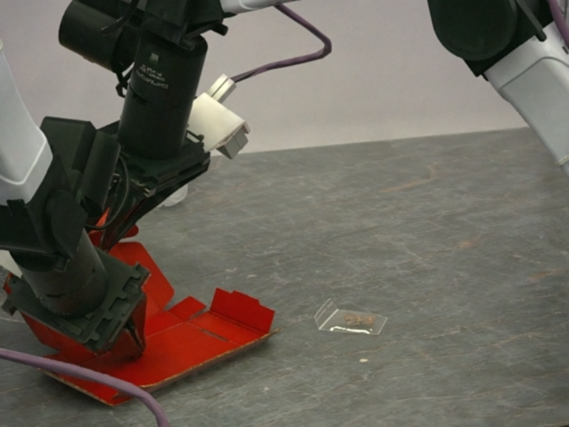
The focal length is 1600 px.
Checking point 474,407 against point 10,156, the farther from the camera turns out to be point 474,407.
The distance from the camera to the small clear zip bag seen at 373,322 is 5 feet.
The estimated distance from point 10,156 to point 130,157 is 1 foot.
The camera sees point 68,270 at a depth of 4 feet.
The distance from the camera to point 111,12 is 4 feet.
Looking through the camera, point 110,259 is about 4 feet away.
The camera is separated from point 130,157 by 4 feet.
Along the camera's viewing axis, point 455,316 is 5 feet out.
